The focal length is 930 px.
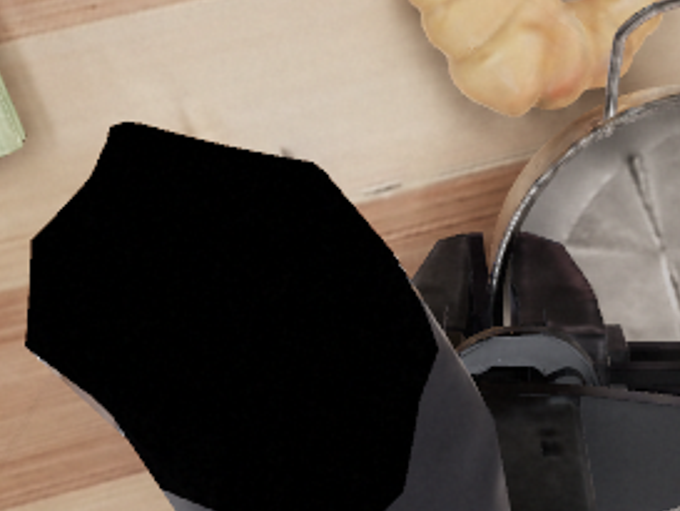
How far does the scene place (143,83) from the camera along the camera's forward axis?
22.7cm

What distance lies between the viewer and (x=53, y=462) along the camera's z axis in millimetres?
266

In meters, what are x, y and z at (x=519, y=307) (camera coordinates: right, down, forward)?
(0.035, 0.010, 0.181)

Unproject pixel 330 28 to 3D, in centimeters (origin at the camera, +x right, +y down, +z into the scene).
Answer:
(-0.2, -5.5, 22.2)

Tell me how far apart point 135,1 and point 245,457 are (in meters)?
0.21

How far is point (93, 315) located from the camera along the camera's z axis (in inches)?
0.74

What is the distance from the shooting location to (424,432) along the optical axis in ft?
0.06

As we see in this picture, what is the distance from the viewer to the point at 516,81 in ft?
0.66

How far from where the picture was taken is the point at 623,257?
221 mm

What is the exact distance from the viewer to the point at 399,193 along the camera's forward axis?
23.8 centimetres

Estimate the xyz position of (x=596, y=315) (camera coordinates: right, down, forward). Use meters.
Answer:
(0.048, 0.011, 0.171)

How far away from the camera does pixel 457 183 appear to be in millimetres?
237

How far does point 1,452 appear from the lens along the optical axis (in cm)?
26.4

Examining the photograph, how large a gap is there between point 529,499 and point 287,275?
118 millimetres
